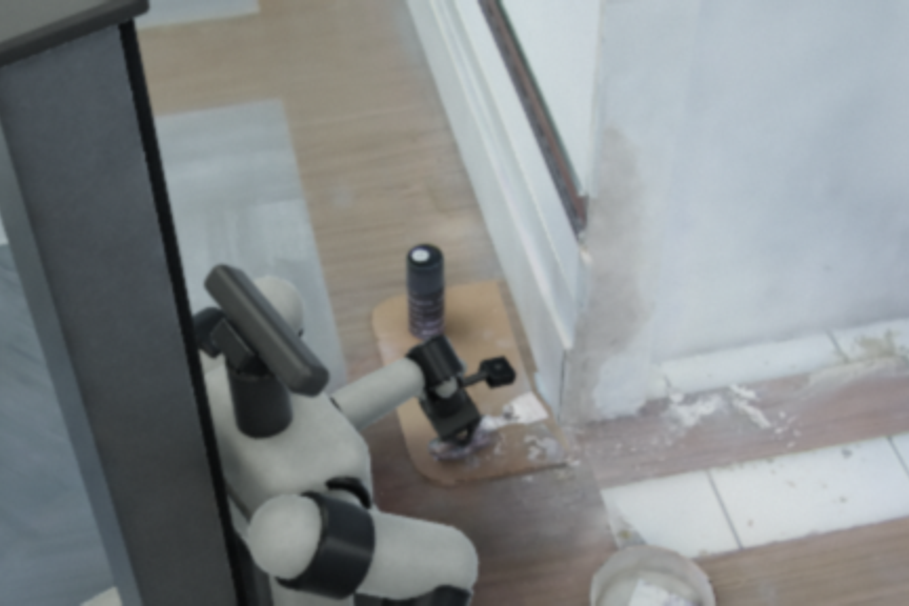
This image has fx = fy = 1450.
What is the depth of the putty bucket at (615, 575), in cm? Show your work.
True size ≈ 15.8 cm
Edges: (593, 575), (706, 575)
Size in the image = 706 - 593 = 113 px
Distance = focal length * true size / size in the image = 1450 * 15.8 / 113 = 202.7 cm
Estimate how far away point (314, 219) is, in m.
2.64
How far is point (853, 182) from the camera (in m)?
2.19
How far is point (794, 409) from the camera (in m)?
2.33
